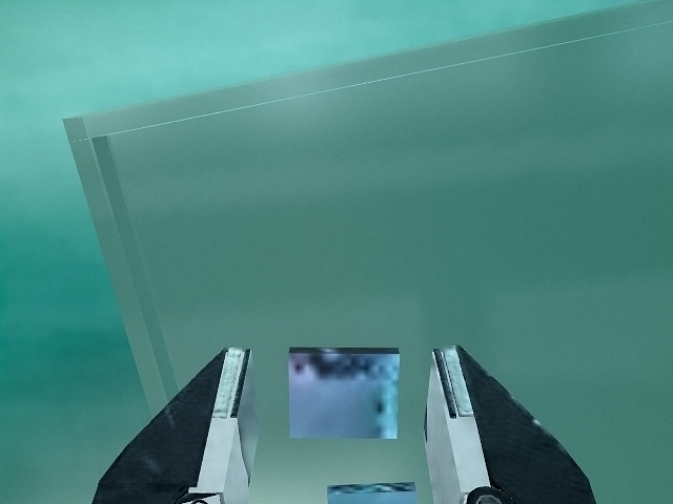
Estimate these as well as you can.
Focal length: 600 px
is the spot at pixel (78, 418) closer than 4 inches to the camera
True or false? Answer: false
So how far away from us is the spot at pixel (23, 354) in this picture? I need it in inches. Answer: Roughly 7.2 inches.
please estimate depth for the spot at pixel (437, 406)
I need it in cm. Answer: About 12.6 centimeters from the camera.
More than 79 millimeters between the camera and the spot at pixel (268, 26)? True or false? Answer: true
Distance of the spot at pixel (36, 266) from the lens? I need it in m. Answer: About 0.177 meters from the camera.
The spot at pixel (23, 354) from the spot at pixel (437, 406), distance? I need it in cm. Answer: They're about 13.1 centimeters apart.
